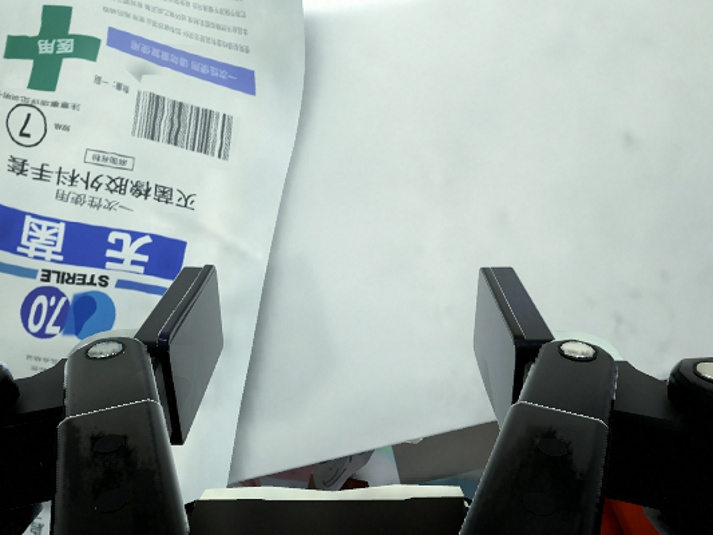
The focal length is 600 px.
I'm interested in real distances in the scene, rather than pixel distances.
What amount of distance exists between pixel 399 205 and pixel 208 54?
10.2 centimetres

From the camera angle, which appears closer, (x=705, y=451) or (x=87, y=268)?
(x=705, y=451)

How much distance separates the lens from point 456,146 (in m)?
0.247

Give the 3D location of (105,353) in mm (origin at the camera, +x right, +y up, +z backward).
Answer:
(-38, -13, -91)

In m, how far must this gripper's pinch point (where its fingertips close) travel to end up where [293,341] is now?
0.091

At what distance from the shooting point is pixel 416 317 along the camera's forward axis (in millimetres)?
230

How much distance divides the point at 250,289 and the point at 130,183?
0.062 metres

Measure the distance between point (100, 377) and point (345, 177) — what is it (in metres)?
0.170

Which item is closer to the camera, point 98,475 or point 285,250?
point 98,475

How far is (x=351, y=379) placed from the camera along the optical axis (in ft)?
0.738

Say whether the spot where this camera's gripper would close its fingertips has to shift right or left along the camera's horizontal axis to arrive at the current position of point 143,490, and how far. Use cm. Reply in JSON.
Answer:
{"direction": "left", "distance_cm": 2.0}

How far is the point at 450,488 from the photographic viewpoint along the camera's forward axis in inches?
2.76

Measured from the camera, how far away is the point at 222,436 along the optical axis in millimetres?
213

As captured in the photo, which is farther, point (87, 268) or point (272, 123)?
point (272, 123)

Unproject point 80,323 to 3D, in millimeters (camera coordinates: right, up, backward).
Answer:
(-99, -20, -217)

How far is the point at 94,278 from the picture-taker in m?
0.220

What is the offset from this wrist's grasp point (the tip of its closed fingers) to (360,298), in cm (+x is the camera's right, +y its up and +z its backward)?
(0.3, -0.5, -9.0)

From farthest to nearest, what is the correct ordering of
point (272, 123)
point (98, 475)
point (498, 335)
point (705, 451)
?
point (272, 123) → point (498, 335) → point (705, 451) → point (98, 475)

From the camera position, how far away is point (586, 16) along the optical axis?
262 mm

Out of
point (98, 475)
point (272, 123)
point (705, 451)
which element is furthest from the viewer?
point (272, 123)

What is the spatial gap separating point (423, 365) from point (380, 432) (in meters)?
0.029

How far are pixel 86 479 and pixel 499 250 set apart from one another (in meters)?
0.197

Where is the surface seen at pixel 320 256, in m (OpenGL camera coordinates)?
(-0.014, 0.004, -0.236)

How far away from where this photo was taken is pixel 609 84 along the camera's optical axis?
0.254 m

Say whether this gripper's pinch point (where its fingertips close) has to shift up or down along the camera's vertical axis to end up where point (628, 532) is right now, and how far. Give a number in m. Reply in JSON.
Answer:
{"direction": "down", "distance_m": 0.135}

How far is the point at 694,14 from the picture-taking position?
10.31 inches
